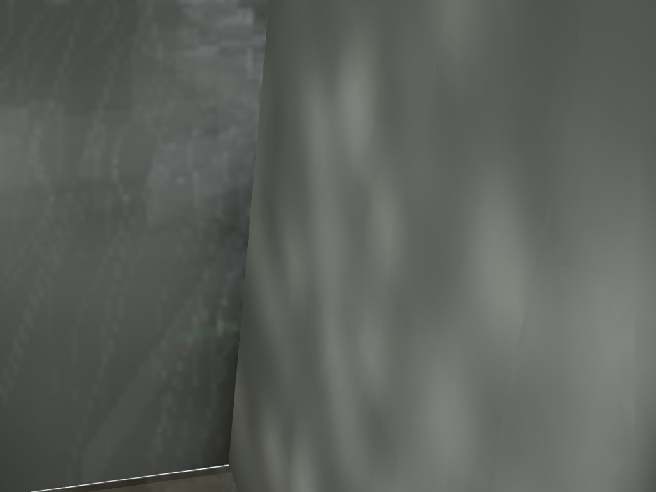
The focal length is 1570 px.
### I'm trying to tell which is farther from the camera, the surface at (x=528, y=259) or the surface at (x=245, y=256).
The surface at (x=245, y=256)

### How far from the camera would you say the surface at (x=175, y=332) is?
3.39m

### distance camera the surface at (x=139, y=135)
3.08m

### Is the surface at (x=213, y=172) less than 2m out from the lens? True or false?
False

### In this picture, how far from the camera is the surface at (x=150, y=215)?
3.20m

